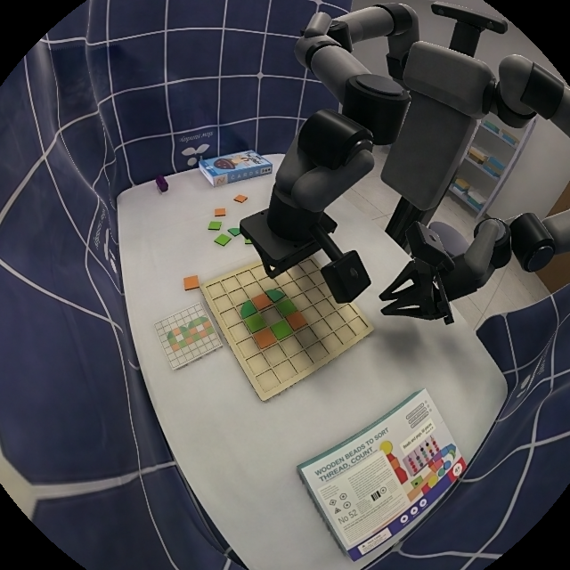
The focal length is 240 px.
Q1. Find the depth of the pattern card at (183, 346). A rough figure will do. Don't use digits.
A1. thirty-three centimetres

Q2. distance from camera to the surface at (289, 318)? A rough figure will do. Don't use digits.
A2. thirty-seven centimetres

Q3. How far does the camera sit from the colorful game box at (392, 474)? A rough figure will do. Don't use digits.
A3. twenty-two centimetres

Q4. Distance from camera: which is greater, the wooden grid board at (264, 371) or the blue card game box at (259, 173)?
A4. the blue card game box

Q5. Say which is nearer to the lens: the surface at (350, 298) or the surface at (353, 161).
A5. the surface at (353, 161)

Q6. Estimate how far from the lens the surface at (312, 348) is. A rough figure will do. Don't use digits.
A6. thirty-five centimetres

